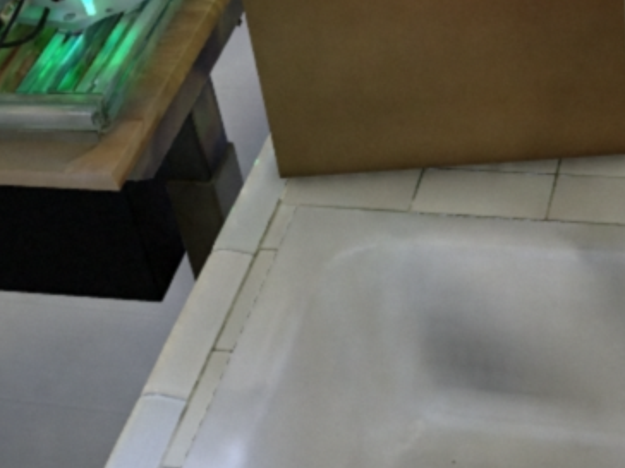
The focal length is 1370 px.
the spot at pixel [200, 263] or the spot at pixel [567, 141] in front:
the spot at pixel [567, 141]
distant one of the spot at pixel [500, 155], the spot at pixel [109, 31]:
the spot at pixel [109, 31]
distance camera to the spot at pixel [6, 189]:
1.80 m
the spot at pixel [217, 208] range from camera:
1.82 m
the spot at pixel [273, 218] camera range:
1.13 m
range the spot at pixel [109, 31] to the spot at pixel [200, 263]:
0.37 m
